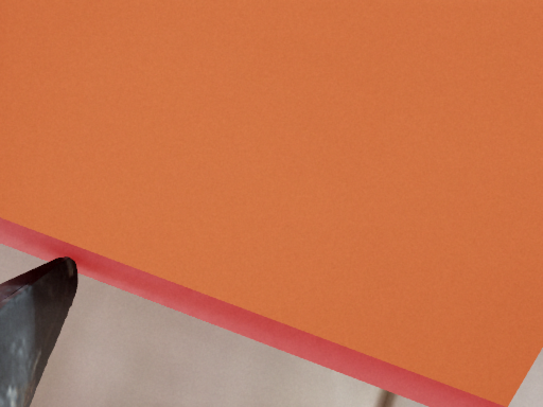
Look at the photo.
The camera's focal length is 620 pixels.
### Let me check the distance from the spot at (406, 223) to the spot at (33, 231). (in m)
0.064 m.

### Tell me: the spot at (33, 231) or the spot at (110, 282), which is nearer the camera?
The spot at (33, 231).

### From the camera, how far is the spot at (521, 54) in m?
0.112 m.

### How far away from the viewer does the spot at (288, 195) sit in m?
0.105 m.

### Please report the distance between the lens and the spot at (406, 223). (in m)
0.103 m.

